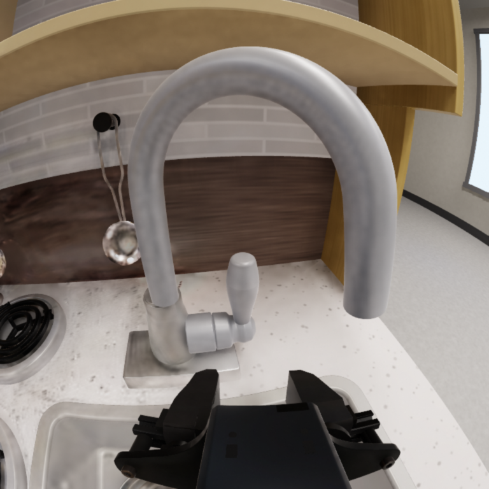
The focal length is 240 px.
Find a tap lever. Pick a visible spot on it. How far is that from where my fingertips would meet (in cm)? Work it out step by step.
Where the fingertips would meet: pixel (254, 385), depth ≈ 11.8 cm
Tap lever: pixel (237, 289), depth ≈ 14.9 cm
Ahead = object depth - fingertip depth = 14.9 - 11.8 = 3.1 cm
Right of the fingertips ≈ -1.0 cm
Down from the fingertips ≈ -4.9 cm
Distance = √(ahead² + right² + down²) = √(3.1² + (-1.0)² + (-4.9)²) = 5.9 cm
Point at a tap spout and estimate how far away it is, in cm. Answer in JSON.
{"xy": [367, 191], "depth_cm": 6.3}
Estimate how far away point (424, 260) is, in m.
1.463
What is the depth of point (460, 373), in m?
0.652
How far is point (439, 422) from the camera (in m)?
0.115
